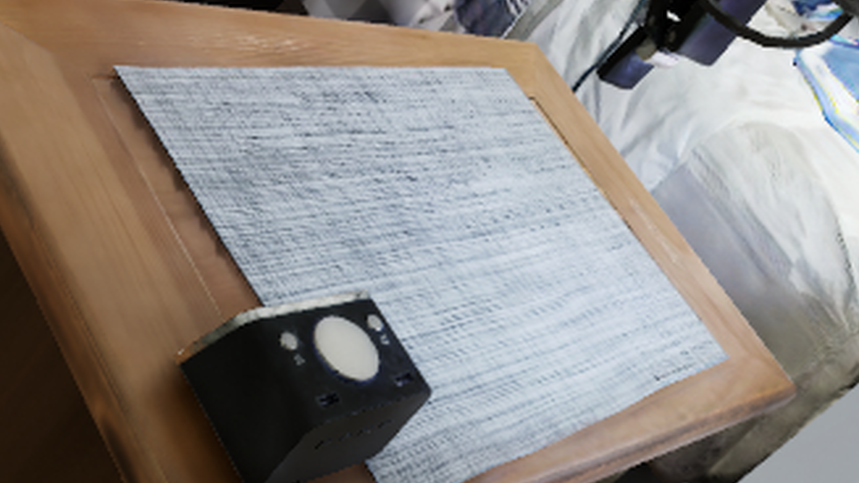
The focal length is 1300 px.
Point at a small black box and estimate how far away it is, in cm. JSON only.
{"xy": [345, 384], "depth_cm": 65.4}
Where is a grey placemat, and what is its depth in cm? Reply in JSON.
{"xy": [547, 303], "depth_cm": 95.8}
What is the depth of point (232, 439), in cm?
64.7
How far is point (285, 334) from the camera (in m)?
0.650
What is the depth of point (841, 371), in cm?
138.6
